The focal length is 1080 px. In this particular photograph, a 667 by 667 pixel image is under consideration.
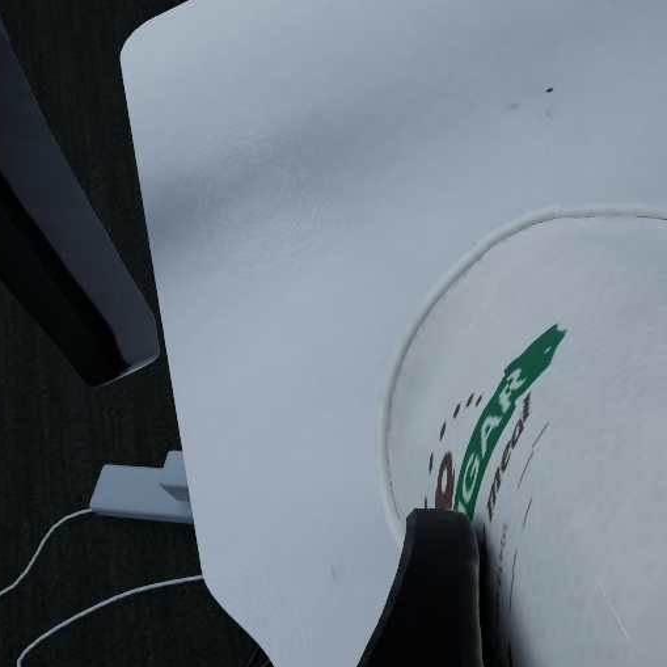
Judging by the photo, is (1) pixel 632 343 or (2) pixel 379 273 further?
(2) pixel 379 273

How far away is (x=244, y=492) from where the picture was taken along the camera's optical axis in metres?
0.48

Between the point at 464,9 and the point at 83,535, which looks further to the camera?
the point at 83,535

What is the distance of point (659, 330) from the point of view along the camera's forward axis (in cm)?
9.9

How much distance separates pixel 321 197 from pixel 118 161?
133.6 centimetres

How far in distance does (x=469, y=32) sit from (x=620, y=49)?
86mm

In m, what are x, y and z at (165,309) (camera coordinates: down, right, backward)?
(-0.012, -0.086, -0.553)

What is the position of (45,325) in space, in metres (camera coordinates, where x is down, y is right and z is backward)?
(-0.001, -0.032, -0.122)

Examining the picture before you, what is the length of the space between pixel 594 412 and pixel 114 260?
0.07m

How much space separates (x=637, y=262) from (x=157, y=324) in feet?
4.91

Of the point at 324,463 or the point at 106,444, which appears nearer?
the point at 324,463

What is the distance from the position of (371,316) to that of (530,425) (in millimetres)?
398

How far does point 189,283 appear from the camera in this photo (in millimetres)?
557

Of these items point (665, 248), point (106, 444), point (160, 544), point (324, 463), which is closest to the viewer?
point (665, 248)

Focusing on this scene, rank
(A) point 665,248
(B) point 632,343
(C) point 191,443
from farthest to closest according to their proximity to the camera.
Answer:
1. (C) point 191,443
2. (A) point 665,248
3. (B) point 632,343

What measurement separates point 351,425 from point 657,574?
0.41 meters

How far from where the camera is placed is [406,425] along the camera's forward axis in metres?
0.16

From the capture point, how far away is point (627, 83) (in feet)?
1.70

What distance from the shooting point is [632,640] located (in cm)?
7.1

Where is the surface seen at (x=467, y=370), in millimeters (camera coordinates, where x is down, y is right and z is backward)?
(5, 17, -137)

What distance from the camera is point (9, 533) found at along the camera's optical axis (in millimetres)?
1487

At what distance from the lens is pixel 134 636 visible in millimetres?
1333

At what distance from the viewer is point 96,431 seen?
60.06 inches
